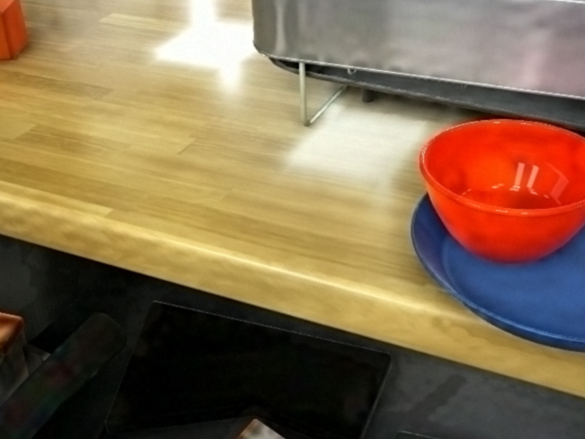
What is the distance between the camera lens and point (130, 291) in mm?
1480

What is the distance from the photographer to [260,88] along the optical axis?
72.0cm

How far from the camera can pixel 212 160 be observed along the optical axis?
61.6cm

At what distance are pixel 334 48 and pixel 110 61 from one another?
0.276m

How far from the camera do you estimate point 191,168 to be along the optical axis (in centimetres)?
60.7

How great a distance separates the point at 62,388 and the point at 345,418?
43.1 centimetres

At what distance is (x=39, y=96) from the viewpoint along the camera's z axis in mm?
726

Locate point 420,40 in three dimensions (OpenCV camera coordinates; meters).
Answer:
(0.086, -0.120, 0.566)

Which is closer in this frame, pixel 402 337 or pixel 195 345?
pixel 402 337

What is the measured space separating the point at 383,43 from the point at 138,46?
1.048 ft

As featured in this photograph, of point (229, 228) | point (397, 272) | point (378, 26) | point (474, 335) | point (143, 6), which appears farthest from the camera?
point (143, 6)

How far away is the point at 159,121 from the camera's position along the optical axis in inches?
26.53

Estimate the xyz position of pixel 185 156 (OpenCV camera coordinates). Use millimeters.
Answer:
(-79, -46, 623)

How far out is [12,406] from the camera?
86.0 centimetres

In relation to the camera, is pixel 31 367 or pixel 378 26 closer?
pixel 378 26

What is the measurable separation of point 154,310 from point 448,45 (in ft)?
3.037

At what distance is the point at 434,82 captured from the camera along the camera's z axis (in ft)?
2.067

